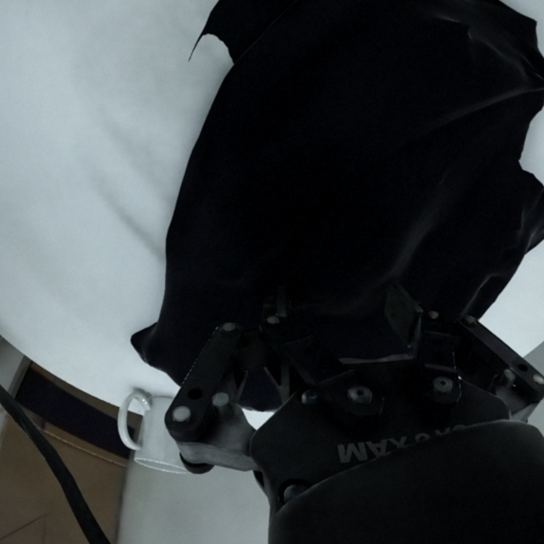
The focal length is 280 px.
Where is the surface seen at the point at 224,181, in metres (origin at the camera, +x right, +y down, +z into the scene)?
(-0.023, -0.043, 0.130)

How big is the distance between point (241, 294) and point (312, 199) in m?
0.079

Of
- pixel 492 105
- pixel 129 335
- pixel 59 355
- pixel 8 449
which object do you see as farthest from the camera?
pixel 8 449

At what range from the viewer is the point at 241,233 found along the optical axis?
135 mm

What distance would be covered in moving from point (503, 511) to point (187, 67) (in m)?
0.181

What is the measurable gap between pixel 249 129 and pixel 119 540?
1383mm

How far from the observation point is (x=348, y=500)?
33 millimetres

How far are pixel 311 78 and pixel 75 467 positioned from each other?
127.3 centimetres

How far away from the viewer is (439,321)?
0.112 meters

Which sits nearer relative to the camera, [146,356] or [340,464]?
[340,464]

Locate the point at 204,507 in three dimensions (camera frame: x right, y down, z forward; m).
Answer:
(-0.220, 0.740, 0.661)

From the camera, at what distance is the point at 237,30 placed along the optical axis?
0.100 meters

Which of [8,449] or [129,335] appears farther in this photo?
[8,449]

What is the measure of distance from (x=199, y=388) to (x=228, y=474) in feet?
2.890

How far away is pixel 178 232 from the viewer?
16.4 centimetres

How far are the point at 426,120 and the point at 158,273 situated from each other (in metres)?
0.195

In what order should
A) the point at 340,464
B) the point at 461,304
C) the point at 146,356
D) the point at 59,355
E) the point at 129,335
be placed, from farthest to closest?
1. the point at 59,355
2. the point at 129,335
3. the point at 146,356
4. the point at 461,304
5. the point at 340,464

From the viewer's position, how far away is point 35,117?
0.118 metres

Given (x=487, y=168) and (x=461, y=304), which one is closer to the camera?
(x=487, y=168)

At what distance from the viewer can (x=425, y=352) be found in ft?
0.283

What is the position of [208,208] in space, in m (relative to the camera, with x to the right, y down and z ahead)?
(-0.033, -0.033, 0.143)

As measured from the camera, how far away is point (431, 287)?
0.177 metres

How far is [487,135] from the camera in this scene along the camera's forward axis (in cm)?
9.9
